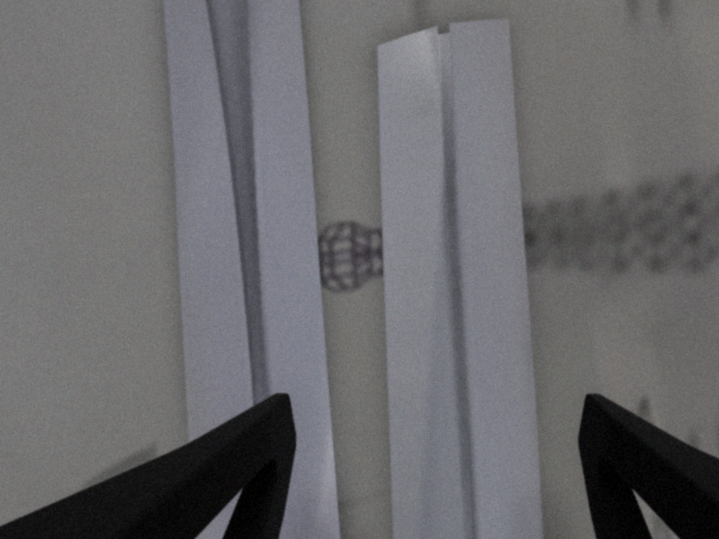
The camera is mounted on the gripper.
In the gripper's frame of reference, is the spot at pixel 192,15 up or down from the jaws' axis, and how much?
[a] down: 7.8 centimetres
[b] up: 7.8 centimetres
[b]
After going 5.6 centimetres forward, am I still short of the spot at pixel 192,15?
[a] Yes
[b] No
[a]
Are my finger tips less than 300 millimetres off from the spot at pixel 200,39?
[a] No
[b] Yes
[b]
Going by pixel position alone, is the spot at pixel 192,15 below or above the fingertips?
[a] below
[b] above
[b]
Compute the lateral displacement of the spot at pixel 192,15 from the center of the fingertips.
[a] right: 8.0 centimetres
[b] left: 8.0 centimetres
[b]
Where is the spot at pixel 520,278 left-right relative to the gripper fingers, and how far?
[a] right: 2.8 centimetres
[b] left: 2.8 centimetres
[a]
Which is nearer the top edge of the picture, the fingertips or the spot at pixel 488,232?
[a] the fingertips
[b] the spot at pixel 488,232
[b]
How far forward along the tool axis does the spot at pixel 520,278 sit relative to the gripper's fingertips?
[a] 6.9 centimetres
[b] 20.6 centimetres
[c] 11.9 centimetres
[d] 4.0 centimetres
[a]
